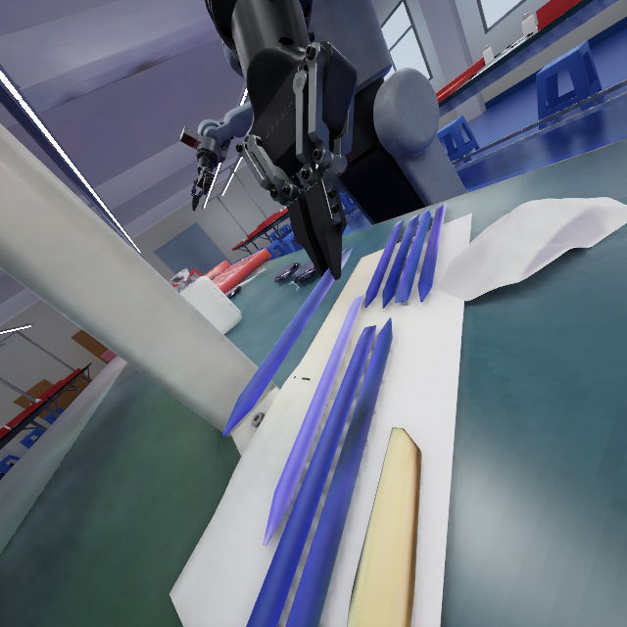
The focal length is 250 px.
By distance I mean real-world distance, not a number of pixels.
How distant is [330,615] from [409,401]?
6.8 centimetres

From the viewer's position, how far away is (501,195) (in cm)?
19.6

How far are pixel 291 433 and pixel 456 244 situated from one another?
0.17m

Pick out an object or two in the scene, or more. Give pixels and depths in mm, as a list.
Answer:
- white metal post [79, 242]: 119 mm
- blue stick [429, 269]: 157 mm
- white cloth [565, 224]: 119 mm

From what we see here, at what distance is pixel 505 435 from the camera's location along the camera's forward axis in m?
0.08

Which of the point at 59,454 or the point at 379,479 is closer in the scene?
the point at 379,479

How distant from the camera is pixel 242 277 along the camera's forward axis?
28.90 inches

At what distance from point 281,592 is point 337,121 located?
217mm

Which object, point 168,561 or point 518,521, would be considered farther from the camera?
point 168,561

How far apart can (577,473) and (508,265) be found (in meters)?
0.09

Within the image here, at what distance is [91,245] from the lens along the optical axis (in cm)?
12.1

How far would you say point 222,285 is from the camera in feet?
2.32

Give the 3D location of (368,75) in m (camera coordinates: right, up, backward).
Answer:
(0.103, 0.441, -0.459)

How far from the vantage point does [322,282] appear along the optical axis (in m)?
0.16

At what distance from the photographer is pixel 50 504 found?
0.27 meters

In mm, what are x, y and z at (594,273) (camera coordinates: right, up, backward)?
(114, 16, -100)

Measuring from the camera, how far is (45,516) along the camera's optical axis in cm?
25.3

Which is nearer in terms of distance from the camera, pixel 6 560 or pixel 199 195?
pixel 6 560
